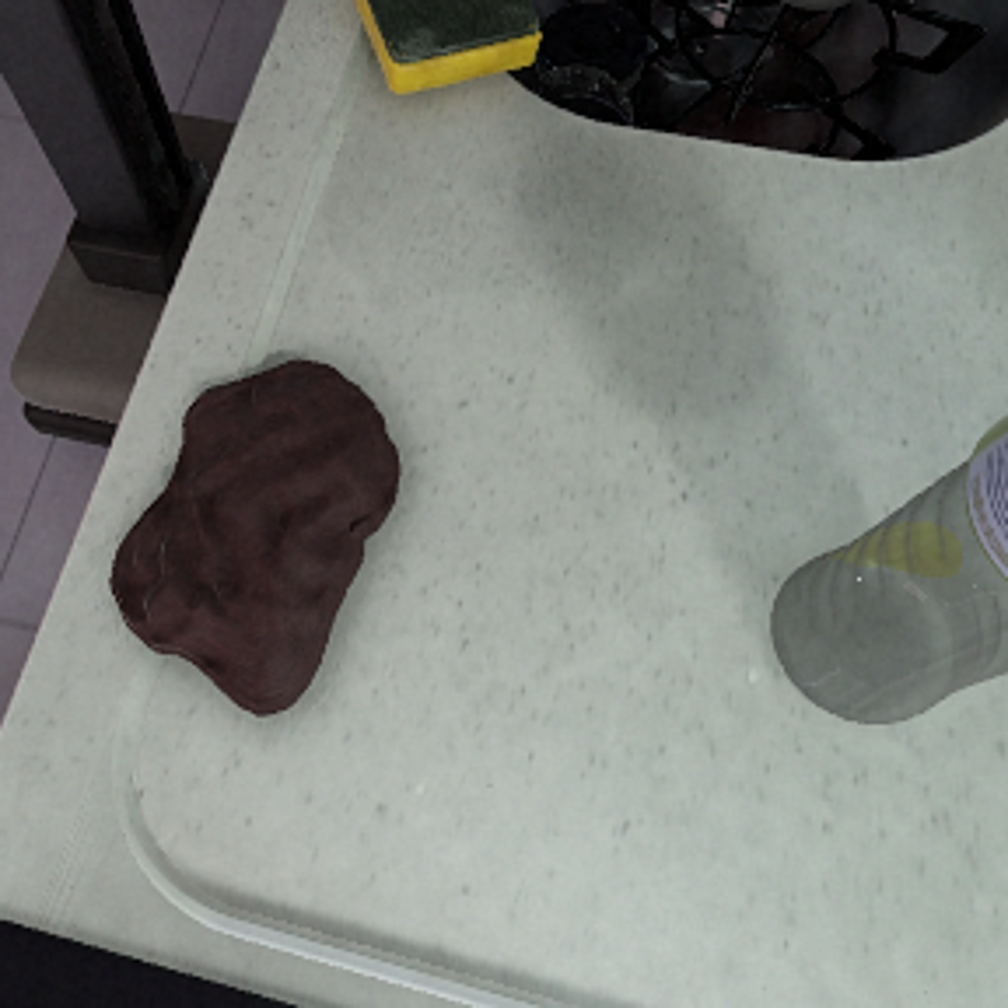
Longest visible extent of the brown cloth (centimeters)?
It's 13.2 centimetres long.
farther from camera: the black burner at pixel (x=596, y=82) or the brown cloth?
It would be the black burner.
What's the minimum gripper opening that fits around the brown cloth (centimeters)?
It's about 8.4 centimetres across.
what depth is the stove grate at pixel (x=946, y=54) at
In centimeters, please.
The stove grate at pixel (x=946, y=54) sits about 53.3 centimetres away.
